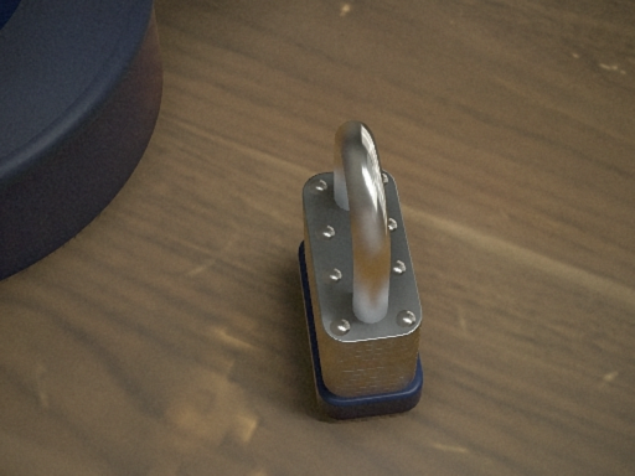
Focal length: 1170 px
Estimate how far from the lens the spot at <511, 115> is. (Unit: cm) Roughly 34.9 cm from the viewpoint.
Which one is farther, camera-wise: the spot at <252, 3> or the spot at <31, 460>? I'd go with the spot at <252, 3>.
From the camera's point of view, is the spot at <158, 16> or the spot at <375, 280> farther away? Farther: the spot at <158, 16>
